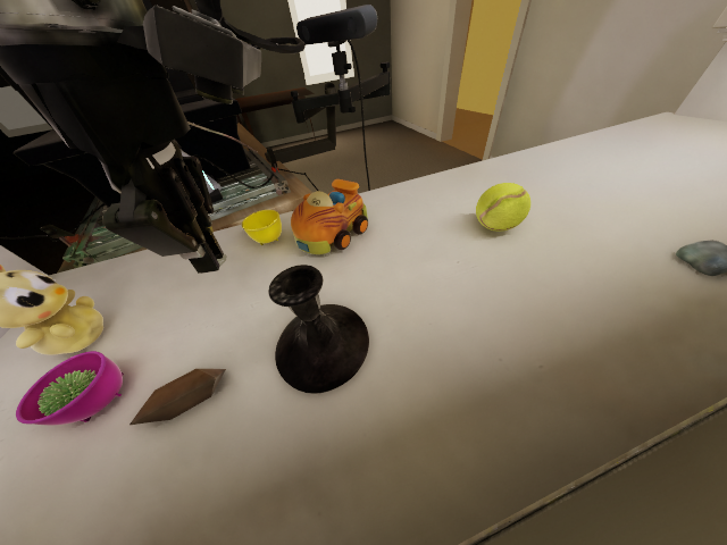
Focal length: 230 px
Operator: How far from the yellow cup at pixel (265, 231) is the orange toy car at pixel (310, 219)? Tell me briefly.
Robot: roughly 3.4 inches
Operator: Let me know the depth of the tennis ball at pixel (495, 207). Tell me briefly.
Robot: It's roughly 11.4 inches from the lens.
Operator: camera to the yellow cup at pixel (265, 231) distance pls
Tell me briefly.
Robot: Looks like 13.4 inches.
